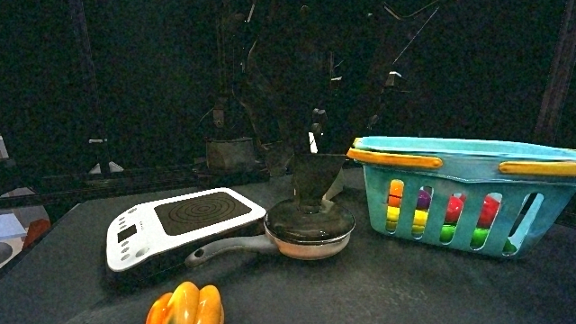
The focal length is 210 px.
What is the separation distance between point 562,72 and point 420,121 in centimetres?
23.9

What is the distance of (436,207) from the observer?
256 millimetres

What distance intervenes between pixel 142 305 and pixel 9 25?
805 millimetres

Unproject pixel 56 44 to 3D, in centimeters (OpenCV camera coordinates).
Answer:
(-57.3, -29.0, 52.0)

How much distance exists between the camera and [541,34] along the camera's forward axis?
0.357 m

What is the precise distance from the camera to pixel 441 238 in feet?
0.905

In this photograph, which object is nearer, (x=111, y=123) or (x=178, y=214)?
(x=178, y=214)

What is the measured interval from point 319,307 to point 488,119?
497 millimetres

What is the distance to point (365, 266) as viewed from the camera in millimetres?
242

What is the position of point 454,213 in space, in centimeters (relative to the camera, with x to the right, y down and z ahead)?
(22.9, 7.1, 29.0)

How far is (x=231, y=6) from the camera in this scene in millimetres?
114

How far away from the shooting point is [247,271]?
0.234 meters

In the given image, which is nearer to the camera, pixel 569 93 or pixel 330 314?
pixel 330 314

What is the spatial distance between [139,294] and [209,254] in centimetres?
7.7

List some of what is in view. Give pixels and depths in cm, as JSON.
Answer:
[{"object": "teal basket", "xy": [443, 164], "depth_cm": 22.7}, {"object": "smoked lid", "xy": [306, 220], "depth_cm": 25.3}]

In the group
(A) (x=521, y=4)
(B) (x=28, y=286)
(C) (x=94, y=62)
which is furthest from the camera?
(C) (x=94, y=62)

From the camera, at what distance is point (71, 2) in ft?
1.586

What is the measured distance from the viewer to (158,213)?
0.296 m
